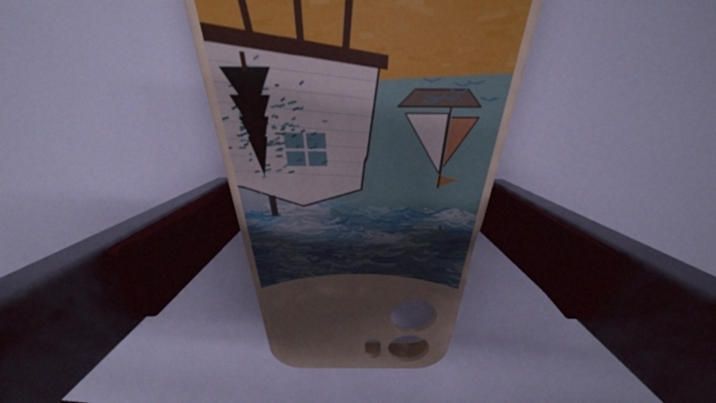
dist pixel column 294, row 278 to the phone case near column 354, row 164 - 4.7 cm
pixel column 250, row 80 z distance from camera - 5.1 cm
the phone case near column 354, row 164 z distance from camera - 6.0 cm
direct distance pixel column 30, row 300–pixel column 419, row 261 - 7.9 cm
